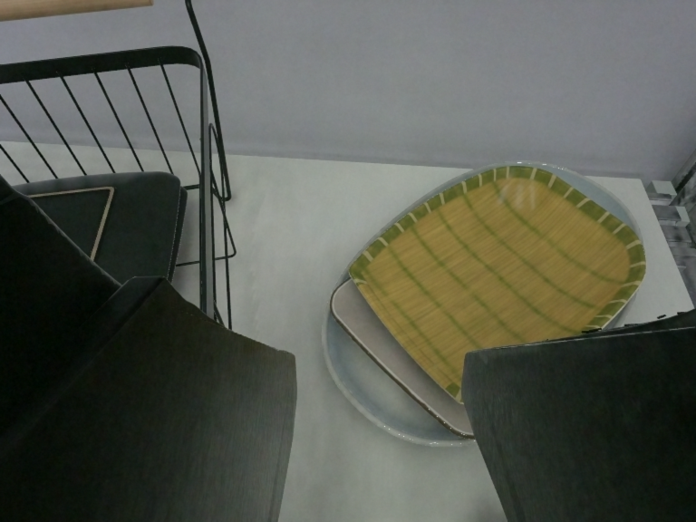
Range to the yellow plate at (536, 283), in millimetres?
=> 374
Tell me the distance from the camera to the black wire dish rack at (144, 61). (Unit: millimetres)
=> 366
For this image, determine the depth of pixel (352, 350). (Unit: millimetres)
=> 357
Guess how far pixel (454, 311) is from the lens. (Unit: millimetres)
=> 359
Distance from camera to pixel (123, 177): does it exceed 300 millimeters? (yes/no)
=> yes
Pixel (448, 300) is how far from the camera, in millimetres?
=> 365
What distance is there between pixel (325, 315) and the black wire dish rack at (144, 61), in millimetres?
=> 253
